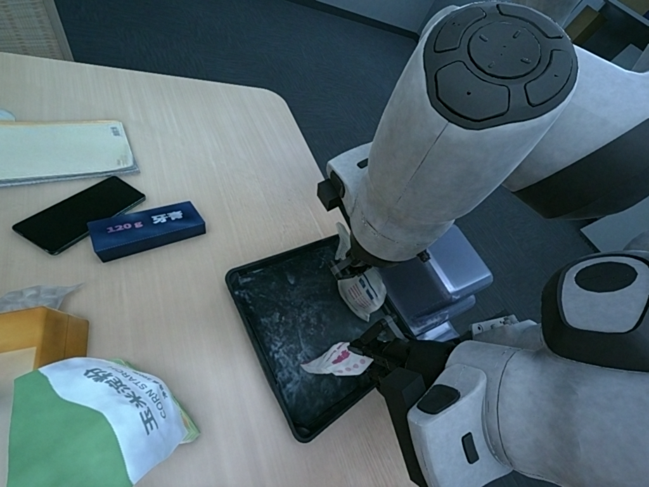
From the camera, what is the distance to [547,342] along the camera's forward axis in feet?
0.654

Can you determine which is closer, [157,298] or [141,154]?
[157,298]

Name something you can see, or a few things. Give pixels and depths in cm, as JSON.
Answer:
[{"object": "dark blue box", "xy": [167, 221], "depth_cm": 45.3}, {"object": "white book", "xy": [40, 151], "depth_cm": 46.1}, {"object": "black slab", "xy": [73, 220], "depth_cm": 42.4}]

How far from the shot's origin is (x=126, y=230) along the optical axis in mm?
420

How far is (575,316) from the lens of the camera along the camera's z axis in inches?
7.38

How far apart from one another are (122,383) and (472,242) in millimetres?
2230

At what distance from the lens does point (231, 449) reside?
35.8cm

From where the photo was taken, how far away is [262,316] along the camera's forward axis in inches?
18.08

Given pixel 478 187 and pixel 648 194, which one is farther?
pixel 648 194

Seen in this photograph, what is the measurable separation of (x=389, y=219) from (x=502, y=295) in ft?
6.746

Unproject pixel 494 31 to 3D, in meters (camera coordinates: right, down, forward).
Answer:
(0.078, -0.098, 0.125)

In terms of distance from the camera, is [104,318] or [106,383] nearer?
[106,383]

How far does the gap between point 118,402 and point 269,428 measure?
0.217 meters

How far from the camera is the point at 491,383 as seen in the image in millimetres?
203

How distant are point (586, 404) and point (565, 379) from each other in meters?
0.019

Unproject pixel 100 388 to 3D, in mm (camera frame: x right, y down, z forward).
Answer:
(-200, 129, 243)

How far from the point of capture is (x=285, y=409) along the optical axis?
0.375m

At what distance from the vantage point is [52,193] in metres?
0.443
